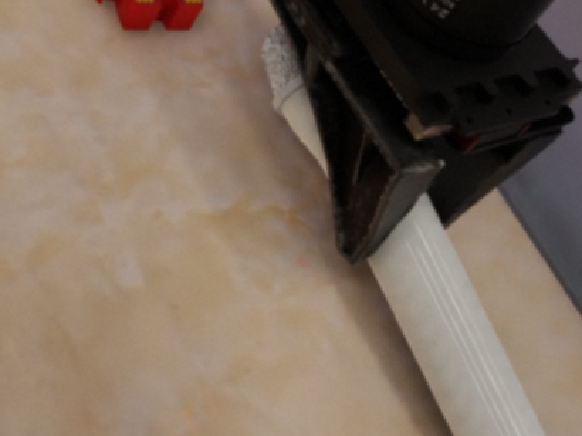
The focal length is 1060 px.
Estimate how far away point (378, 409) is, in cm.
42.3
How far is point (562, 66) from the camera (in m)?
0.397
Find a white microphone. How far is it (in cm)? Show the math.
Pixel: (437, 345)
Edges: (417, 362), (492, 326)
Size in pixels = sqrt((492 - 417)^2 + (362 - 326)^2) = 83 px
Actual size: about 3.3 cm
Distance = focal length * actual size / size in pixels = 1060 * 3.3 / 83 = 42.1 cm
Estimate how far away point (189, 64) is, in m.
0.498
